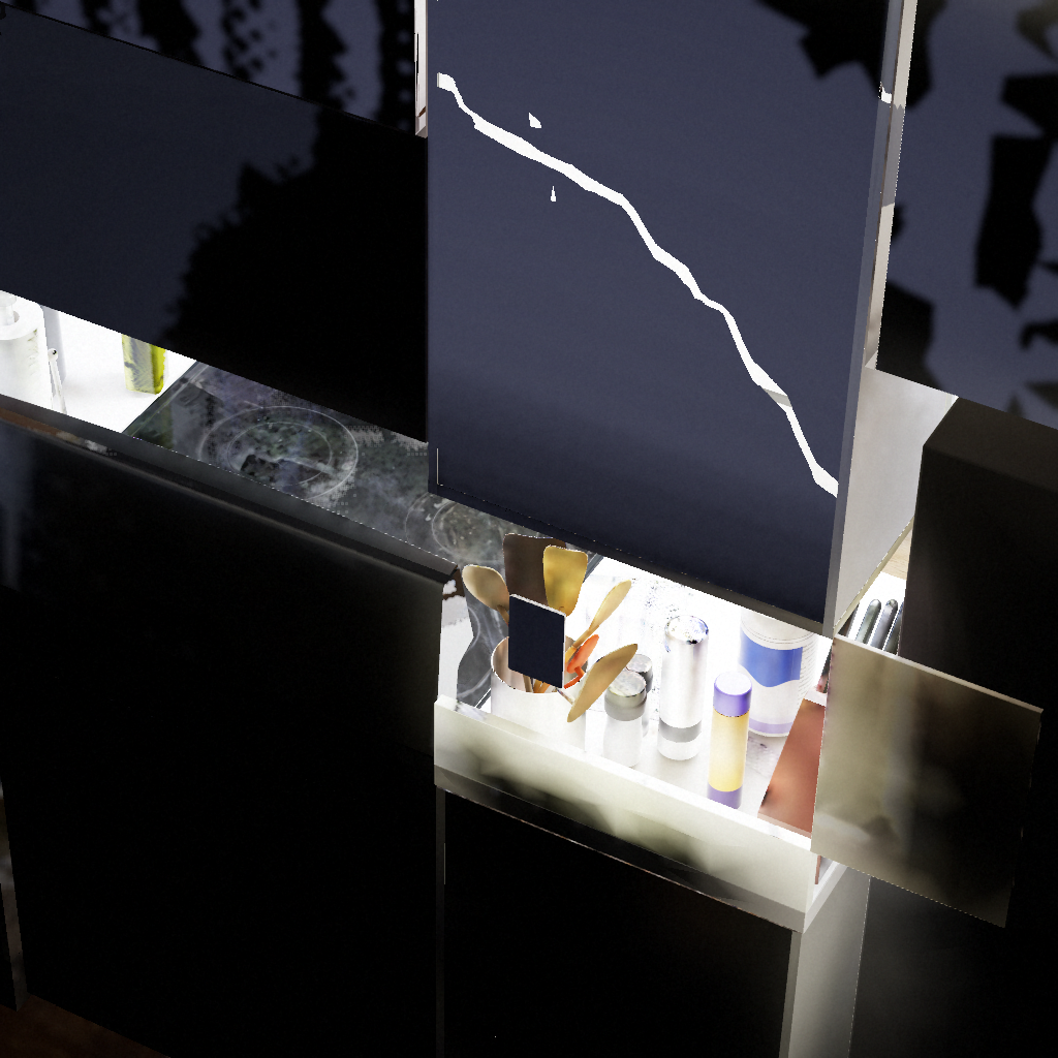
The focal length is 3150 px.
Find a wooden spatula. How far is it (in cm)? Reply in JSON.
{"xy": [563, 595], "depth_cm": 410.3}
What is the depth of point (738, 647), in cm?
418.6
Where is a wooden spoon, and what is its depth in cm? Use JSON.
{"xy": [489, 592], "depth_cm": 413.3}
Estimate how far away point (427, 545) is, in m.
4.52
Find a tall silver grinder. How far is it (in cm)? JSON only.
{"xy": [687, 683], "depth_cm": 409.8}
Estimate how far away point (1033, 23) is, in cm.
306.9
